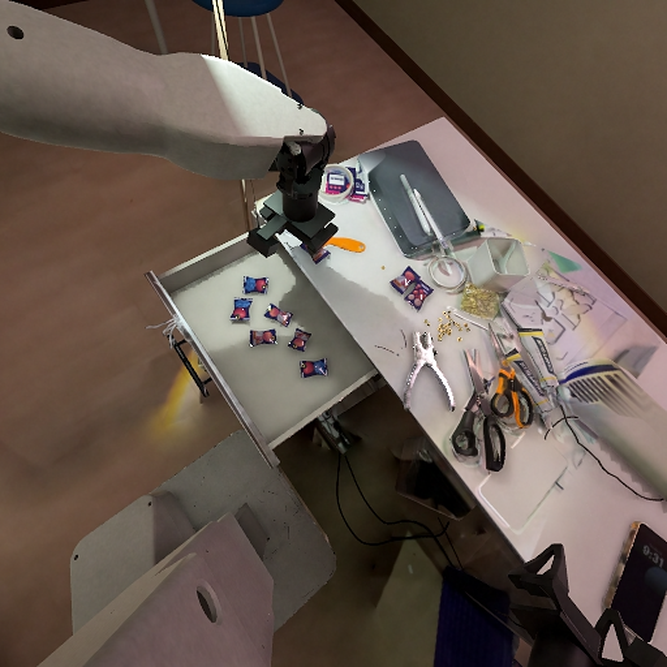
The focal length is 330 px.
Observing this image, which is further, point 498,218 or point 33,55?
point 498,218

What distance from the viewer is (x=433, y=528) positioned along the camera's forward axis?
1.23 m

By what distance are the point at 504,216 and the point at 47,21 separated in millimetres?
845

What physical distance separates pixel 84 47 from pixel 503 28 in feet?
6.69

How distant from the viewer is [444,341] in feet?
2.18

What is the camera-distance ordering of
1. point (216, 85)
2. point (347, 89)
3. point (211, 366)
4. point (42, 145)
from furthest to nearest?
1. point (347, 89)
2. point (42, 145)
3. point (211, 366)
4. point (216, 85)

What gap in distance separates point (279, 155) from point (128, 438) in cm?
120.1

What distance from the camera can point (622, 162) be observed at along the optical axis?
146.2cm

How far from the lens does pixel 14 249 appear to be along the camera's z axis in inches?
53.92

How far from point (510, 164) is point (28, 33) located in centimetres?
215.4

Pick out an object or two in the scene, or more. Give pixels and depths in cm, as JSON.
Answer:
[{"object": "white pen cup", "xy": [489, 266], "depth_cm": 65.8}, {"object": "desk drawer", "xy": [219, 271], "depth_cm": 75.0}]

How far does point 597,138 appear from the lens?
4.889 ft

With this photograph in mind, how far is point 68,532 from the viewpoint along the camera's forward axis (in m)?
1.08

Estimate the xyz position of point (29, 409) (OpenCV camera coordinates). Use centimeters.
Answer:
(-110.0, 27.6, 118.1)

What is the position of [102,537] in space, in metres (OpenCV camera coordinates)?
(-0.559, 0.492, 0.789)

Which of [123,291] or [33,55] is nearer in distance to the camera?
[33,55]

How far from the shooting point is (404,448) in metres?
1.28

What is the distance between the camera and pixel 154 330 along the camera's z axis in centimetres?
133.6
